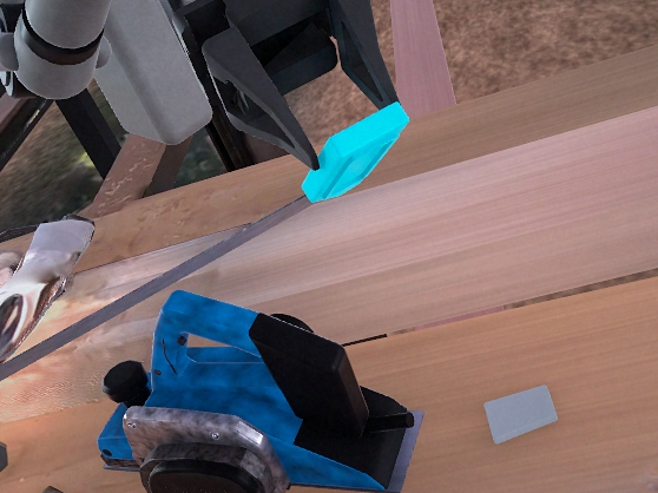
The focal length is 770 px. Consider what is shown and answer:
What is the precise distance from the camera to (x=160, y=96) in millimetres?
1089

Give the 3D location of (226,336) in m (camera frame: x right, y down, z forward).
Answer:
(-0.072, 0.063, 0.541)

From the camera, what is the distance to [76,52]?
0.625m

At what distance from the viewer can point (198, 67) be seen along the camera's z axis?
0.429 metres

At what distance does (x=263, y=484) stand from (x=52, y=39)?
37.7 centimetres

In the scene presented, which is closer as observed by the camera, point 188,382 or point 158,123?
point 188,382

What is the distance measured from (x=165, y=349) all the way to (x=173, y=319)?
0.132 feet

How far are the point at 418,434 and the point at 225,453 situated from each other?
14.7cm

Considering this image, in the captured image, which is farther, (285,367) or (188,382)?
(188,382)

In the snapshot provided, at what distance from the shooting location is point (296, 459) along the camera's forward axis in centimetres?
56.9

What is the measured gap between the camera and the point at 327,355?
1.755 ft

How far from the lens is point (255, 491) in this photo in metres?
0.554

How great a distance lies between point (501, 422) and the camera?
0.564 metres

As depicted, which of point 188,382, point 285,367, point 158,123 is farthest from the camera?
point 158,123

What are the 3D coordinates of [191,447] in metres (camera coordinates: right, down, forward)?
(-0.102, 0.150, 0.574)

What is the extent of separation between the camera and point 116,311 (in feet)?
1.376

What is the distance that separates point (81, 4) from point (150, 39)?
514 millimetres
